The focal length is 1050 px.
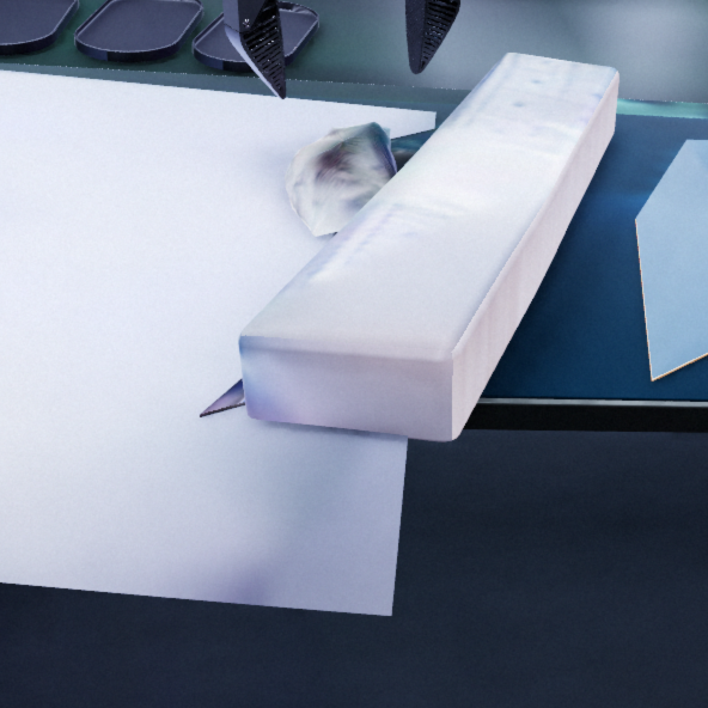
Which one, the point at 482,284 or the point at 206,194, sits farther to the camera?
the point at 206,194

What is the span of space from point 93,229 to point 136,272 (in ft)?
0.192

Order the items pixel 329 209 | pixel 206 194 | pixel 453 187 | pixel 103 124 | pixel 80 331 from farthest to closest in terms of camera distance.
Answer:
pixel 103 124, pixel 206 194, pixel 329 209, pixel 453 187, pixel 80 331

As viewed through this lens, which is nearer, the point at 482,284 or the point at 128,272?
the point at 482,284

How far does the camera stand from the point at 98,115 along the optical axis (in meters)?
0.788

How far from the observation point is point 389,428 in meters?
0.505

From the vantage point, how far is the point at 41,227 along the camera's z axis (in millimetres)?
648

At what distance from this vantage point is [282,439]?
0.501m

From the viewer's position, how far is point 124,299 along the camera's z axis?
1.932 ft

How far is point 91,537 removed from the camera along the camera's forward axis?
46.5 centimetres

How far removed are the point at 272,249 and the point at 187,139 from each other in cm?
16.9

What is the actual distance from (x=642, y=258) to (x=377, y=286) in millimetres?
225

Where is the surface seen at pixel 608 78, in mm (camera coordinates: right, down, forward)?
(190, -207, 758)

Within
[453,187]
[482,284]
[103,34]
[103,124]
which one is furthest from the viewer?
[103,34]

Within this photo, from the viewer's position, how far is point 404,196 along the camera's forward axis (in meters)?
0.588

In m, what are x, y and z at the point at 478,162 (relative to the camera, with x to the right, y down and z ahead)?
(0.076, -0.117, 0.628)

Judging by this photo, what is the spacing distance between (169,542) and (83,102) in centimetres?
45.6

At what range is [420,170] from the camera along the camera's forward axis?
2.025 ft

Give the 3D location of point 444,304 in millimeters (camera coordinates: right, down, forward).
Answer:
(44, -24, 501)

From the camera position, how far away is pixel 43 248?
0.629 meters

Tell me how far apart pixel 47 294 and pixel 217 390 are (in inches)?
5.04

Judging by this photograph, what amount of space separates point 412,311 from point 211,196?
0.245m
